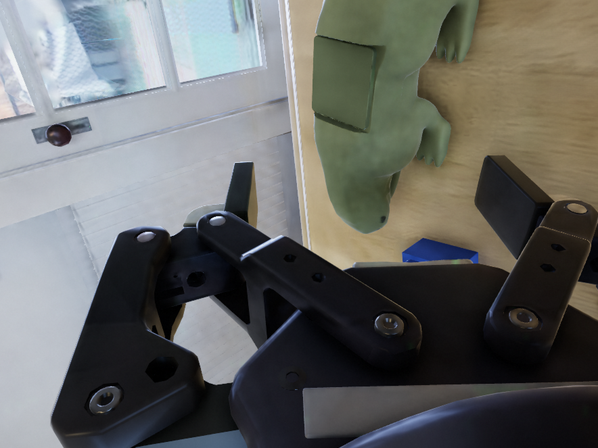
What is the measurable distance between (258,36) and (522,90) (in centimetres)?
135.6

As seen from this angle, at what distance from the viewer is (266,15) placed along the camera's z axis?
1365 mm

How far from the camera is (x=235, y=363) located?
1.744 m

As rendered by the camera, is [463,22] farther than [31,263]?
No

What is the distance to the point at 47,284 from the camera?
1.158 metres

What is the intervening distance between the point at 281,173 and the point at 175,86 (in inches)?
19.97

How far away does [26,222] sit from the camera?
3.537 ft

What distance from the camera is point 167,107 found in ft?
4.057

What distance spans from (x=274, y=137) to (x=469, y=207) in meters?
1.368

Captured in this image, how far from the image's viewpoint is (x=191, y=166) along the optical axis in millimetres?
1336

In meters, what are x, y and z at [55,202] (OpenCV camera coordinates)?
(-0.629, -0.056, 1.091)

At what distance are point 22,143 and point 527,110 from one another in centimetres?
115.7

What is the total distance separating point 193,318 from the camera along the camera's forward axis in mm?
1524

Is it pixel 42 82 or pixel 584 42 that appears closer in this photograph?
pixel 584 42

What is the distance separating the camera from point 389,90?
15.9cm

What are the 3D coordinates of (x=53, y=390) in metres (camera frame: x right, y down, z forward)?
(-0.733, 0.500, 1.260)

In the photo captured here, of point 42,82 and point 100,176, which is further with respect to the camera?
point 100,176
